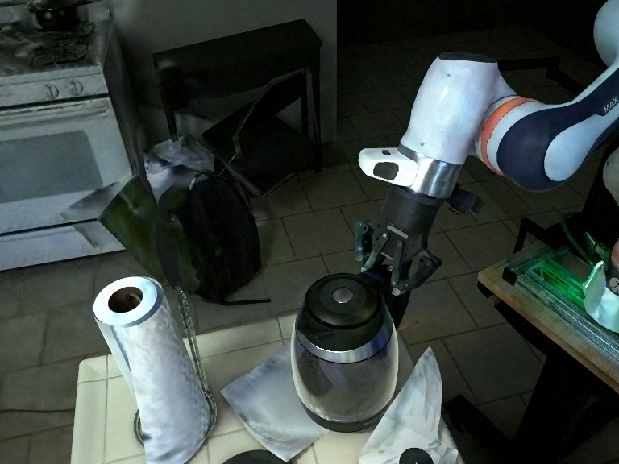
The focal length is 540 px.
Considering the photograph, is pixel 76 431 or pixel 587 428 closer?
pixel 76 431

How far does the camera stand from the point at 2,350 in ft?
7.066

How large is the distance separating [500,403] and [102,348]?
4.965 feet

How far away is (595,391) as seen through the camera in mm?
1205

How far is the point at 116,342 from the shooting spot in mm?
665

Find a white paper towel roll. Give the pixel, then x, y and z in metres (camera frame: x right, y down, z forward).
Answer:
(141,350), at (-0.204, 0.144, 0.657)

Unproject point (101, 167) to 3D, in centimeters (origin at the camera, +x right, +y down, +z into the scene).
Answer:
(-87.8, -27.3, 228.4)

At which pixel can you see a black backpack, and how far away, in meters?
(193, 245), 2.075 meters

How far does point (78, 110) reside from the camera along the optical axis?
210.0 centimetres

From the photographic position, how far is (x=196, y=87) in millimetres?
2386

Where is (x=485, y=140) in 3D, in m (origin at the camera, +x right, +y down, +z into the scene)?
(0.221, -0.115, 0.681)

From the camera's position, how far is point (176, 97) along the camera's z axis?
2.367 m

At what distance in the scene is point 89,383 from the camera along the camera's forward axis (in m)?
0.911

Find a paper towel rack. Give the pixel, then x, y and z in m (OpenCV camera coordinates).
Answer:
(188, 313), at (-0.173, 0.116, 0.772)

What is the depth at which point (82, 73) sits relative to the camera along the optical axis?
2045 millimetres

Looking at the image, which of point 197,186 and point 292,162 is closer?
point 197,186

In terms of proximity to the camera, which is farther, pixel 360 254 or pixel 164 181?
pixel 164 181

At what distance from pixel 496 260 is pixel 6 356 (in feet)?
6.878

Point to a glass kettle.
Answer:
(335, 354)

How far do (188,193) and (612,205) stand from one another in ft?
4.622

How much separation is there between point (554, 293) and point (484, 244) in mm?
1305
